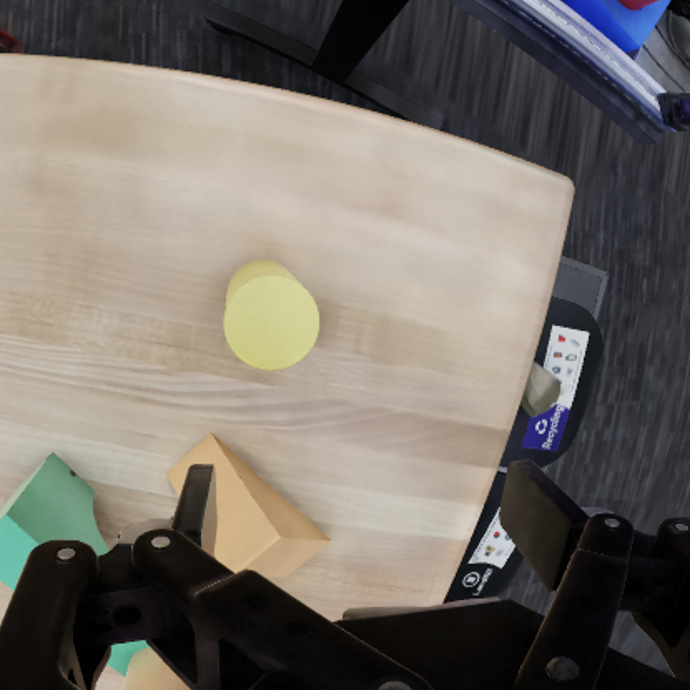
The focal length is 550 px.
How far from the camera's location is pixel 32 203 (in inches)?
9.93

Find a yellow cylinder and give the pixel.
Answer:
(270, 331)

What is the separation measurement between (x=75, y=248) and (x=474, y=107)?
1218 mm

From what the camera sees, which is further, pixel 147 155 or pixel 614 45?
pixel 614 45

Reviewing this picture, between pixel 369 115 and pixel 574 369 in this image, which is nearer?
pixel 369 115

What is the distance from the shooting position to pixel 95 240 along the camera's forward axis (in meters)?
0.264

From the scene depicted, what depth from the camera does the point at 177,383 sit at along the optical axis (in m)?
0.289

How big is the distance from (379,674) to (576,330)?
0.874 metres

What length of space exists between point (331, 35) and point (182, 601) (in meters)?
0.986

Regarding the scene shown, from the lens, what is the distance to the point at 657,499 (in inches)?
64.64

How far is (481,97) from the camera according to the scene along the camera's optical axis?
4.104ft

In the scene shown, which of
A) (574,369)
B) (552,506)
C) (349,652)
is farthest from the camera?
(574,369)

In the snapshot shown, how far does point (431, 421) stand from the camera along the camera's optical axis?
321mm

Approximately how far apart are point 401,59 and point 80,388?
1195 mm

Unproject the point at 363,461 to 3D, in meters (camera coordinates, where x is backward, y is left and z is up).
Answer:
(-0.319, -0.011, -0.068)

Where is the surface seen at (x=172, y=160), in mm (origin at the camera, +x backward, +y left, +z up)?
(-263, 86, 96)

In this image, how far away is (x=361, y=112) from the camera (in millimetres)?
275

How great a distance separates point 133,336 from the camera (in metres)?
0.279
